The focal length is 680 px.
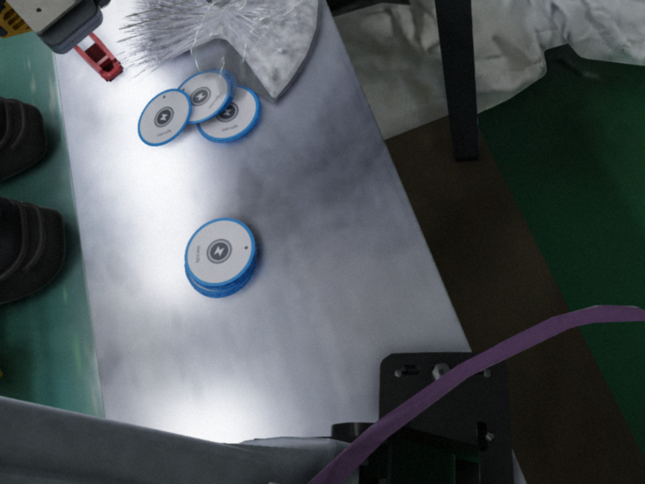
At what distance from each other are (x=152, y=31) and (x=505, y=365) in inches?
14.65

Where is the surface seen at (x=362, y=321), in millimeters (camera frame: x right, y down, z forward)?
(25, 49, 424)

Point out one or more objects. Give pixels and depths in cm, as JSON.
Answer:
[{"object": "blue disc", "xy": [230, 291], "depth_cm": 45.1}, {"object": "red plastic clip", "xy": [104, 58], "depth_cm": 55.8}]

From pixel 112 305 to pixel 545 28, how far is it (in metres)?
1.05

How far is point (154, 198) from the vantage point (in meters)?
0.50

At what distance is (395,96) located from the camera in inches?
47.15

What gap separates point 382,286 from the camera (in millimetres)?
430

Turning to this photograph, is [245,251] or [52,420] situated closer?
[52,420]

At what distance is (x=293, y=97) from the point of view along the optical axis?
50.8cm

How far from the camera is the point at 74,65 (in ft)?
1.89

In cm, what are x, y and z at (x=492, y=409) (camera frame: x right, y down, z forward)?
(9.0, 8.9, 36.0)

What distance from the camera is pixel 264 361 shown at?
0.43 meters

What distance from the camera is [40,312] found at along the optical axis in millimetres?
513

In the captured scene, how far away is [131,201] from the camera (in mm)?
504

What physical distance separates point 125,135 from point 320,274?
0.20 m

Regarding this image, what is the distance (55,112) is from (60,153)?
0.04 m

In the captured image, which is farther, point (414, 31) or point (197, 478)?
point (414, 31)

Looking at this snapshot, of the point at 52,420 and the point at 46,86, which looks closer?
the point at 52,420
